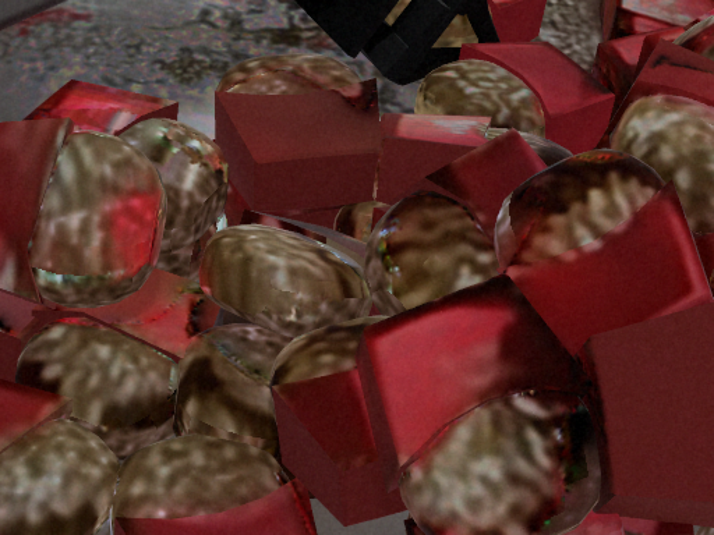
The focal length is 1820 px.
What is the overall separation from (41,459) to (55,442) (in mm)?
10

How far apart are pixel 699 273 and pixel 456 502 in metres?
0.13

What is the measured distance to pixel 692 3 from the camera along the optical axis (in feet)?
3.19

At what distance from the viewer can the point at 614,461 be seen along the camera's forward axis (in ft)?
2.00

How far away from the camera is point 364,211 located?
792 mm

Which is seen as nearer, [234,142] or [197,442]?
[197,442]

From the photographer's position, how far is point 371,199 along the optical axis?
2.624 ft

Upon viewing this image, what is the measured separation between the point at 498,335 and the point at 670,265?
79 millimetres

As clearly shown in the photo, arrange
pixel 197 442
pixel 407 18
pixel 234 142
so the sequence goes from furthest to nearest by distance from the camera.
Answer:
pixel 407 18 → pixel 234 142 → pixel 197 442

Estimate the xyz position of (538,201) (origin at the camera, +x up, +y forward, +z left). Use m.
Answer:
(0.025, 0.697, -0.070)

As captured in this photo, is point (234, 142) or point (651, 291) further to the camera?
point (234, 142)

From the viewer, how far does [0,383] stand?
0.71m

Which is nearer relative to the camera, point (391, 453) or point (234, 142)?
point (391, 453)

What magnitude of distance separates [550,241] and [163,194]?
15.8cm

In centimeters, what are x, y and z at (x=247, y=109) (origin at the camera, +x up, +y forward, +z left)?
(7.0, 79.9, 4.8)

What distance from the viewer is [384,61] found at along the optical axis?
0.89m

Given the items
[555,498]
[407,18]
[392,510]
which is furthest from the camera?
[407,18]

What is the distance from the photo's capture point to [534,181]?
0.70 m

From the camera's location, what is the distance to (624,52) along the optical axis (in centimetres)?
93.2

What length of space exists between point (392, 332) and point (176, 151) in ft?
0.62

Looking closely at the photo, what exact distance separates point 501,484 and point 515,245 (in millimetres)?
118

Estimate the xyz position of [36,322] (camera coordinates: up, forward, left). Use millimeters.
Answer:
(-22, 740, 130)

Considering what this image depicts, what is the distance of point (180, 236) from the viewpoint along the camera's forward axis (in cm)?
76.1
